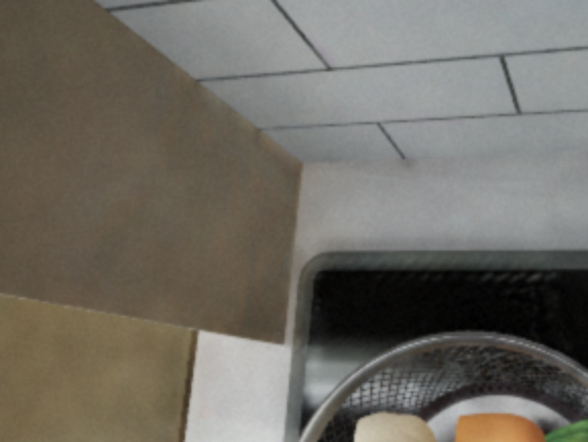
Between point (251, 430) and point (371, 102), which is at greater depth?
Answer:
point (251, 430)
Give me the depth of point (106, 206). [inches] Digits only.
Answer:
7.0
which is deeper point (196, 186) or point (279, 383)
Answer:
point (279, 383)
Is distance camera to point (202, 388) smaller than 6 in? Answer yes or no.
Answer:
no
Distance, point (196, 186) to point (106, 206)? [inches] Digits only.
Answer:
1.5
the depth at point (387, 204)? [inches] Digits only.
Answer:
10.0
